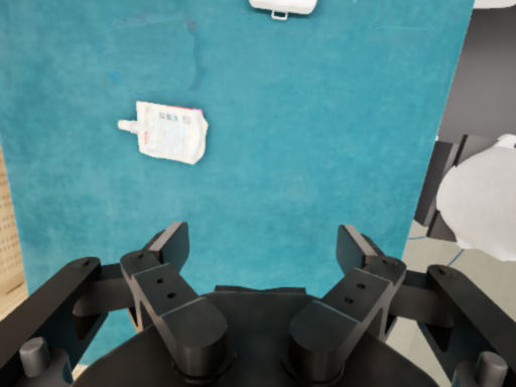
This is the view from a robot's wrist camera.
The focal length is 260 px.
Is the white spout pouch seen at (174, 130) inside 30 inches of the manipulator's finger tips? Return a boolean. true
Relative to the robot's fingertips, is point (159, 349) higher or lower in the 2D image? In the 2D image, point (159, 349) appears lower than the robot's fingertips.
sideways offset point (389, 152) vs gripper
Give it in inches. 7.6 inches to the right.
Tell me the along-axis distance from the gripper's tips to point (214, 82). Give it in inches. 10.9 inches or so.
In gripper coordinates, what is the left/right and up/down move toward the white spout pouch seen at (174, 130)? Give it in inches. The in-plane displacement from the gripper axis to the white spout pouch seen at (174, 130) amounts to 5.3 inches to the left and 2.0 inches up.
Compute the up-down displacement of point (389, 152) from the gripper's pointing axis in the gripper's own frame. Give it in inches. Move 0.7 inches up.
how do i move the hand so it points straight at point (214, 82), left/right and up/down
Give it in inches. 3.0 inches to the left and 4.8 inches up to line up with point (214, 82).
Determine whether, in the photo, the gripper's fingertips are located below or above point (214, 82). In the photo, the gripper's fingertips are below point (214, 82).
